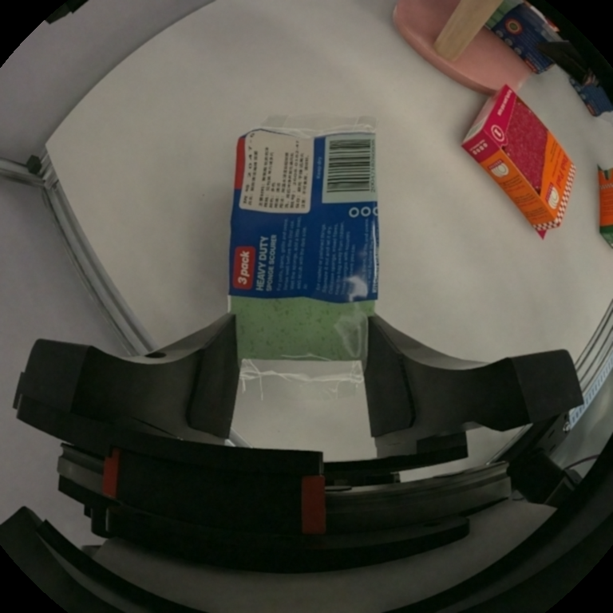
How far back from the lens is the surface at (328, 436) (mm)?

241

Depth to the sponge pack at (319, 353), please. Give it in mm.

128

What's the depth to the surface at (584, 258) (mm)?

226

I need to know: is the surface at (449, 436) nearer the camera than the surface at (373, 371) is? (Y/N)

Y.

